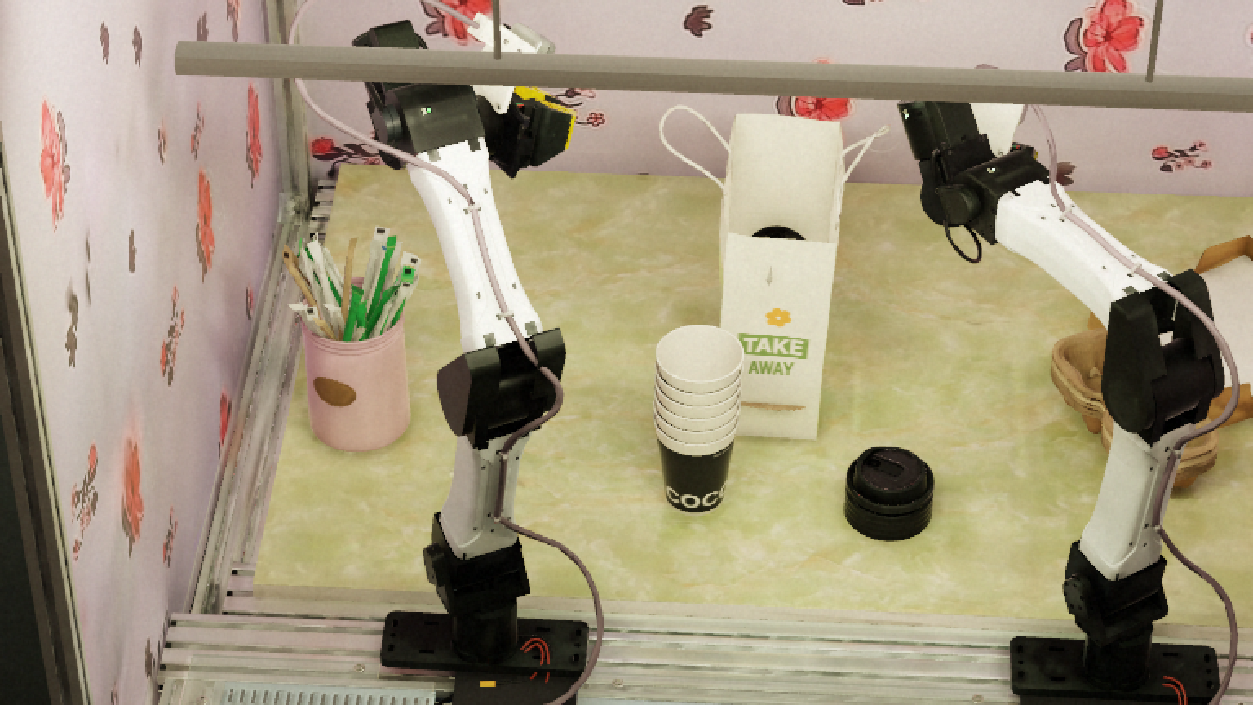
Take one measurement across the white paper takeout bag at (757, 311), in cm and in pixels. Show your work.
Real span ≈ 34.0 cm
Edges: (746, 435), (776, 114)
Apparent span = √((776 − 746)² + (435 − 114)²) = 322 px
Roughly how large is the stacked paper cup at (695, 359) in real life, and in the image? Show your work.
Real span ≈ 8.7 cm
Edges: (655, 359), (743, 359)
Apparent span = 743 − 655 = 88 px
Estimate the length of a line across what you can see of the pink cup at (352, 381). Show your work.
Real span ≈ 10.5 cm
Edges: (307, 386), (407, 377)
Apparent span = √((407 − 307)² + (386 − 377)²) = 100 px
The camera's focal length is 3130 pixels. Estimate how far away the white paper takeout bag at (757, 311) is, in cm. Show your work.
Depth = focal length × real span / apparent span = 3130 × 34.0 / 322 = 330.5 cm
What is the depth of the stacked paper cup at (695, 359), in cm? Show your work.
Depth = focal length × real span / apparent span = 3130 × 8.7 / 88 = 309.4 cm
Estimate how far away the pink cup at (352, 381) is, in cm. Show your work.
Depth = focal length × real span / apparent span = 3130 × 10.5 / 100 = 328.6 cm
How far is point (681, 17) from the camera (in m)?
3.517
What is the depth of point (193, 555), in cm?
323.7
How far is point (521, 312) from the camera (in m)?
2.711
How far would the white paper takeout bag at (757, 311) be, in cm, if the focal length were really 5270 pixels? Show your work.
Depth = focal length × real span / apparent span = 5270 × 34.0 / 322 = 556.5 cm
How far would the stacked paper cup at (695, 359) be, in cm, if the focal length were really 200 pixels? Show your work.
Depth = focal length × real span / apparent span = 200 × 8.7 / 88 = 19.8 cm
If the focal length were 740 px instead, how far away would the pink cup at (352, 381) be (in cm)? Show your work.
Depth = focal length × real span / apparent span = 740 × 10.5 / 100 = 77.7 cm
